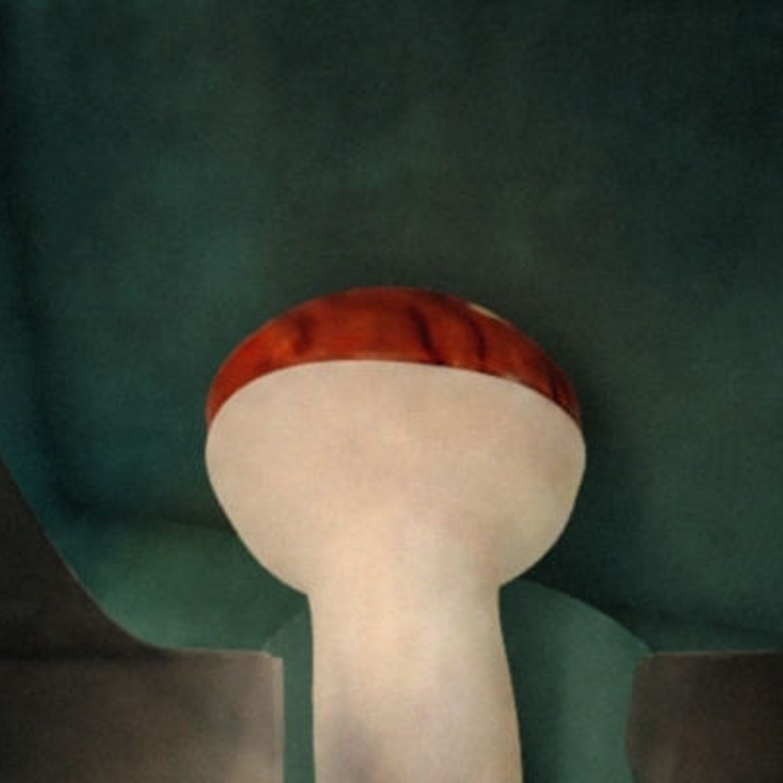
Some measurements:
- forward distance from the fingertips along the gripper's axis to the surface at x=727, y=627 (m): 0.051
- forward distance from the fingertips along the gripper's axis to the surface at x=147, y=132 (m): 0.072
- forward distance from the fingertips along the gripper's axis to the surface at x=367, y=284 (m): 0.064
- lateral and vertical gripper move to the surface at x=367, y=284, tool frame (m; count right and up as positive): (-0.007, 0.015)
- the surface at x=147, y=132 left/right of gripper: left
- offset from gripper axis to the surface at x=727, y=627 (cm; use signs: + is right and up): (4.7, -3.5)
